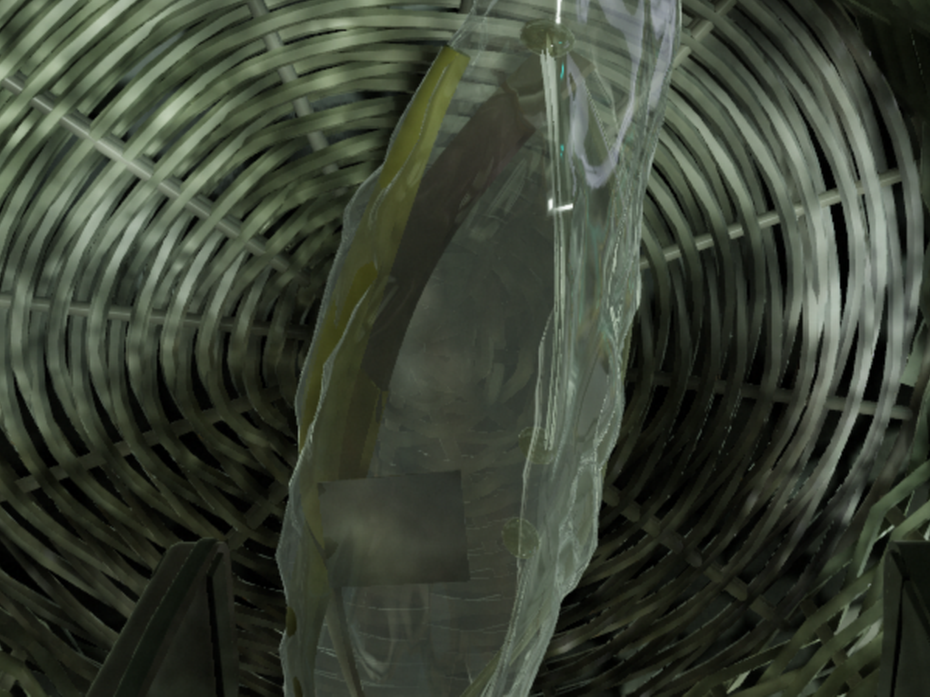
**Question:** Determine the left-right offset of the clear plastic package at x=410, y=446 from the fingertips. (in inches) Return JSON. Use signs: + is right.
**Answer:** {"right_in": -0.8}

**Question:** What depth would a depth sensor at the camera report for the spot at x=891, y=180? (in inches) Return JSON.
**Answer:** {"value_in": 8.1}

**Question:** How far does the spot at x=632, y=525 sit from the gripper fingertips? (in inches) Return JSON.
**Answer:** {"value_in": 3.0}

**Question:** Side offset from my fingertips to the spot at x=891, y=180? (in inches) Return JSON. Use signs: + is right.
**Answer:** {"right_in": 2.2}

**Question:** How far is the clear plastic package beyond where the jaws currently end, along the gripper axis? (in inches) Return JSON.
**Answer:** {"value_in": 1.0}

